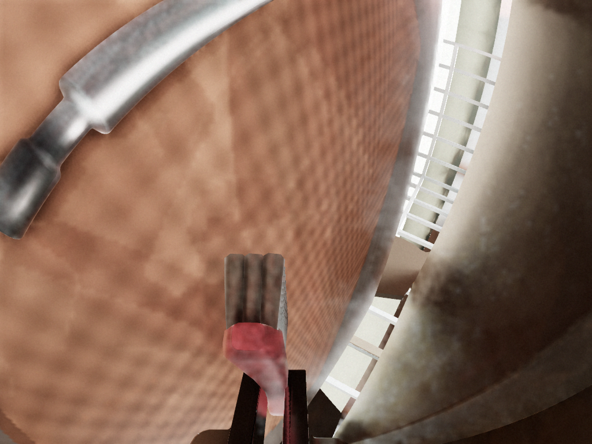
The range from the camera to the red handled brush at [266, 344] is 36 millimeters.
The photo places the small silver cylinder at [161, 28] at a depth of 31 millimeters.
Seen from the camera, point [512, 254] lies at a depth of 120 millimeters.
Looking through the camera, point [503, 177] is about 192 millimeters away.
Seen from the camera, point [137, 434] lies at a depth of 72 millimeters.
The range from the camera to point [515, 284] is 101 millimeters.
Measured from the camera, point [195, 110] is 57 millimeters away.
